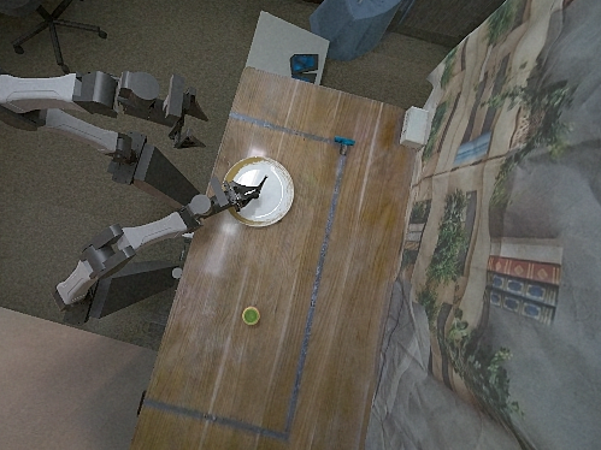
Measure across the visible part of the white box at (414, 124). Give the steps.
Actual size ≈ 14.7 cm
Edges: (411, 146), (417, 108)
Apparent size = √((417 − 411)² + (146 − 108)²) = 38 px
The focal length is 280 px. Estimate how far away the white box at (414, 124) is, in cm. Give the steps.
Depth = focal length × actual size / apparent size = 280 × 14.7 / 38 = 108.3 cm
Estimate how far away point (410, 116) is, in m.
1.046
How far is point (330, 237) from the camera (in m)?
1.014
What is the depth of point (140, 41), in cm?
204.9
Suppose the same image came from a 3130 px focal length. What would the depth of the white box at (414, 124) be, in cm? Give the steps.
Depth = focal length × actual size / apparent size = 3130 × 14.7 / 38 = 1210.8 cm
